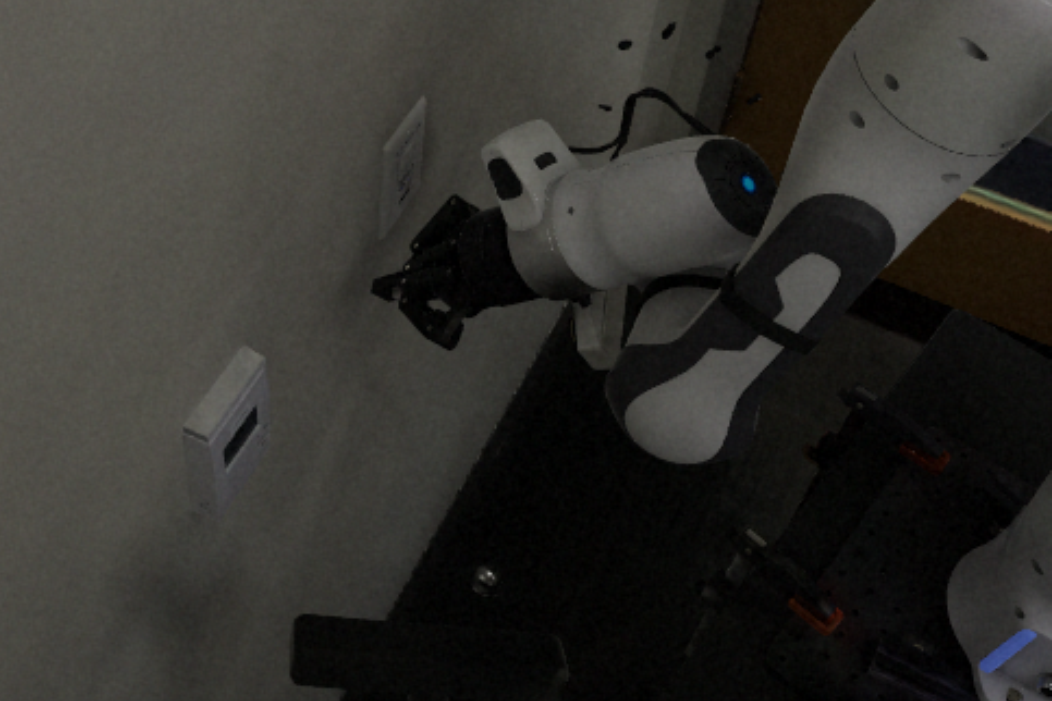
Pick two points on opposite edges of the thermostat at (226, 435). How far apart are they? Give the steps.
Physical span ≈ 10.4 cm
Opposite edges: (189, 491), (267, 377)
Span in pixels = sqrt((267 - 189)^2 + (491 - 377)^2) = 138 px
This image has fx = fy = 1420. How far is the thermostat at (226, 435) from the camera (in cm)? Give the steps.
Depth = focal length * physical span / span in pixels = 1420 * 10.4 / 138 = 107.0 cm
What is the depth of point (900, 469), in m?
1.283
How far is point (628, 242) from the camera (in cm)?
94.4
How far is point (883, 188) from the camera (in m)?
0.791
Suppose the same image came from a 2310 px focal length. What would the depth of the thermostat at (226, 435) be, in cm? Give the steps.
Depth = focal length * physical span / span in pixels = 2310 * 10.4 / 138 = 174.1 cm
